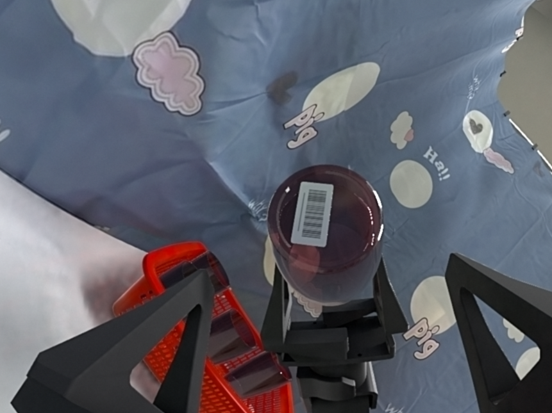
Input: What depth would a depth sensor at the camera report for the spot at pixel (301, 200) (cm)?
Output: 13.1
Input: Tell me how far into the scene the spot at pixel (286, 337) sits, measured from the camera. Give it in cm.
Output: 22.3
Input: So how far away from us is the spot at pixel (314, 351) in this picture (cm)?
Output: 21.5
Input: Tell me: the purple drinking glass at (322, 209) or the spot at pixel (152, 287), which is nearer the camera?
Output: purple drinking glass at (322, 209)
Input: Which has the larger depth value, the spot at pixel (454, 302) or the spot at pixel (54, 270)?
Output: spot at pixel (54, 270)
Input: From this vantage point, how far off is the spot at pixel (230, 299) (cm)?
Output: 54.3
